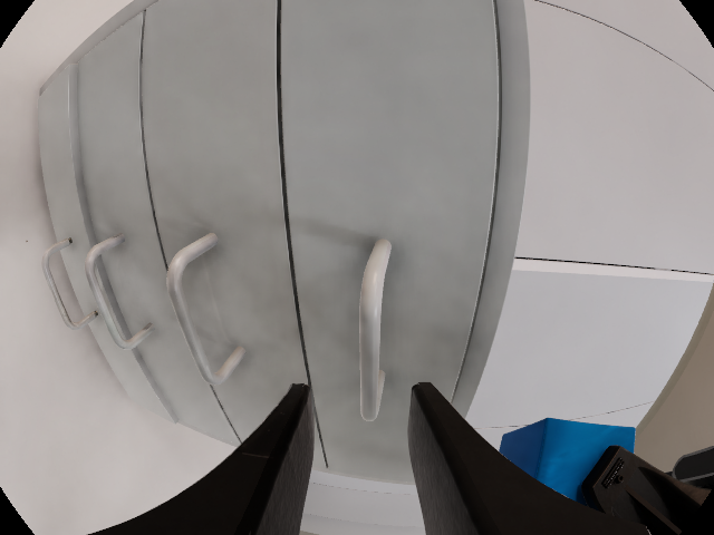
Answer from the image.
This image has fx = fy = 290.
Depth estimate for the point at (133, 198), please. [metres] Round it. It's 0.12 metres away.
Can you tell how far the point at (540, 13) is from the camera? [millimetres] 233 millimetres, roughly.
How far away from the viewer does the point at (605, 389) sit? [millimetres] It's 446 millimetres away.
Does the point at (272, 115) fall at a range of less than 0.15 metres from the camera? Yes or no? yes
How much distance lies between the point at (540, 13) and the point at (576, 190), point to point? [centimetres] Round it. approx 27 centimetres
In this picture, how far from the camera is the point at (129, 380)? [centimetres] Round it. Maybe 20 centimetres.
